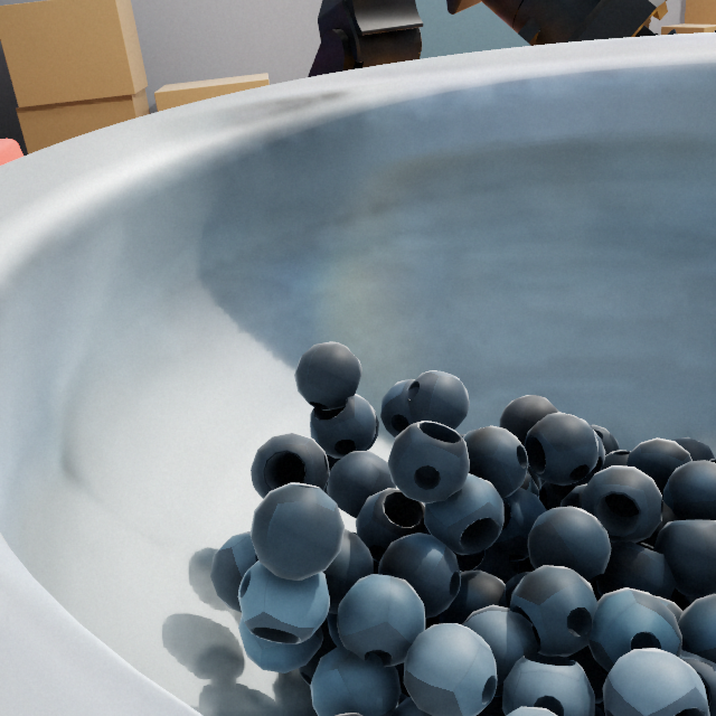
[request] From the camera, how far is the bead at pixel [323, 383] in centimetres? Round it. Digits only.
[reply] 19
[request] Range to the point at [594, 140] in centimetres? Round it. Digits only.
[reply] 29
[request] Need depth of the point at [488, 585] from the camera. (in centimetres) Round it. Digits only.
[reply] 17
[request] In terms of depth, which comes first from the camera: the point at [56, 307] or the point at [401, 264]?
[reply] point at [56, 307]
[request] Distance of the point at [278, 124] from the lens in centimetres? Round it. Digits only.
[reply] 25
